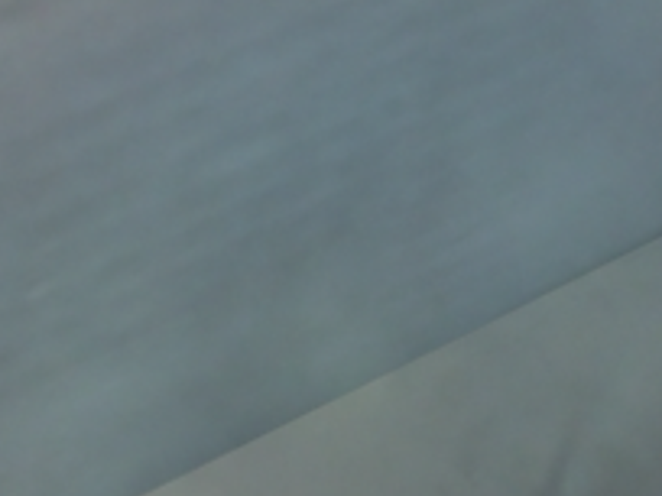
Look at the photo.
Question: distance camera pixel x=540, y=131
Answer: It's about 42.3 centimetres away.

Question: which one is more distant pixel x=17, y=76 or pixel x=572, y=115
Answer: Pixel x=572, y=115 is farther.

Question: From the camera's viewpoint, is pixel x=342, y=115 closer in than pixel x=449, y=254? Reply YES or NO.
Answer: YES

